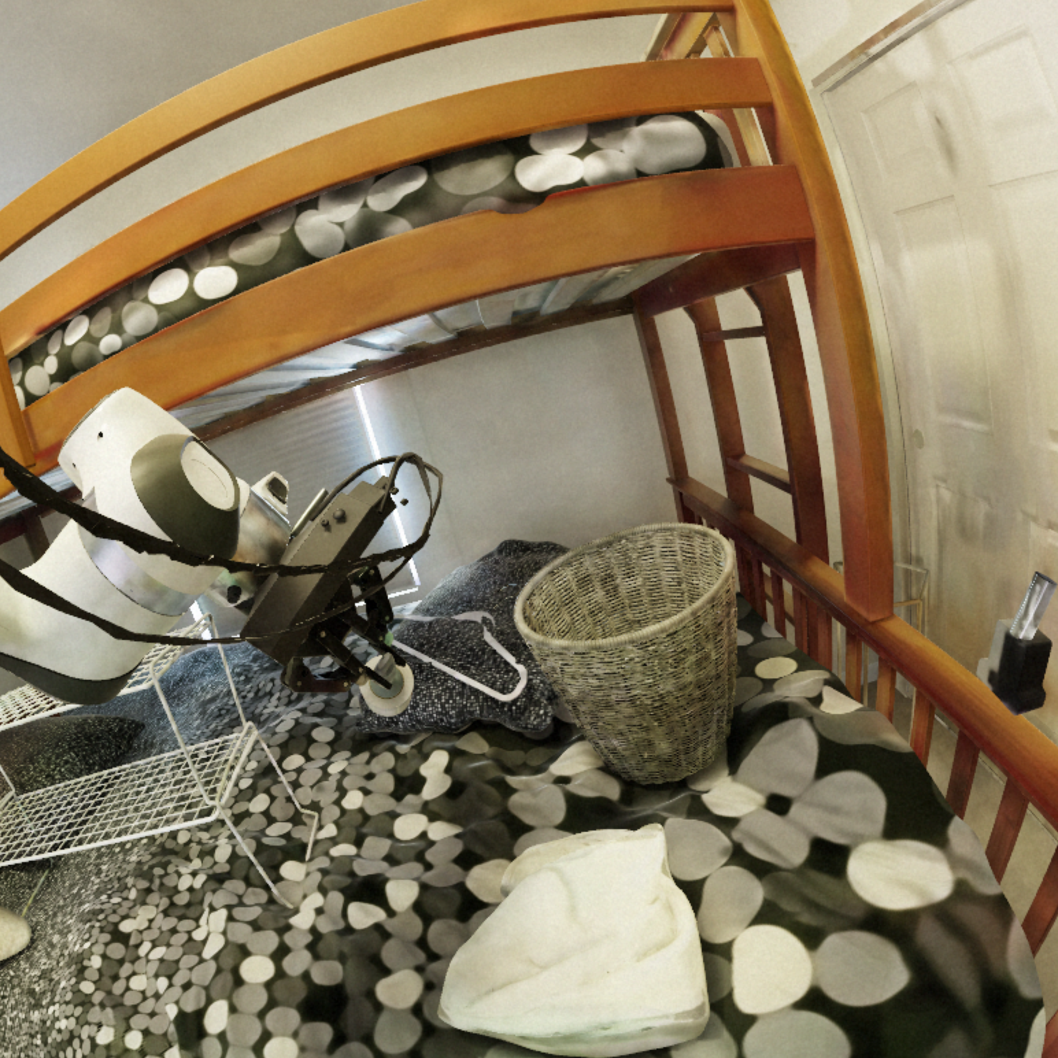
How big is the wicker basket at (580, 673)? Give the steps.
Physical span ~ 34.4 cm
Edge pixels: (625, 529), (625, 779)
Span in the image = 779 - 529 = 250 px
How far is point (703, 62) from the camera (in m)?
0.45
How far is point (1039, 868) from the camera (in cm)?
100.6
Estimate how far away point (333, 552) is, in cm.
40.5
